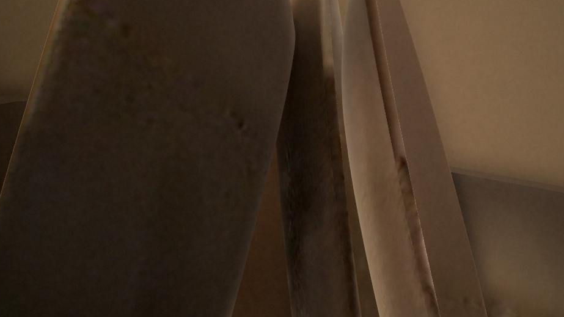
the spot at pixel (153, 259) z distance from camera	48 centimeters
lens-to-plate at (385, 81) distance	52 centimeters
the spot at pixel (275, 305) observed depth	73 centimeters
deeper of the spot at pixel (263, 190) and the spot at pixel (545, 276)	the spot at pixel (545, 276)
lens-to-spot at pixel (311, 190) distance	54 centimeters
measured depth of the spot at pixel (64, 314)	47 centimeters
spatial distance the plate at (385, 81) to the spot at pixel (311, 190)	4 centimeters
